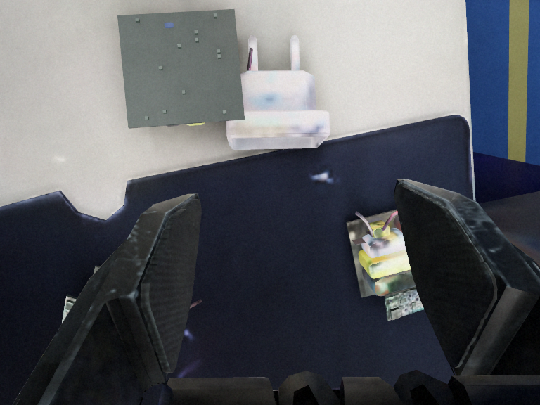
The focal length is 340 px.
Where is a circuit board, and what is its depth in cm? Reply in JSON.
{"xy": [185, 62], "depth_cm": 13.5}
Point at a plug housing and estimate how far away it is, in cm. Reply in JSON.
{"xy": [268, 123], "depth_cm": 13.9}
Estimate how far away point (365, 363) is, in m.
0.209
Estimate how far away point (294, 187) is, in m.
0.175
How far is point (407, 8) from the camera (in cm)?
15.7
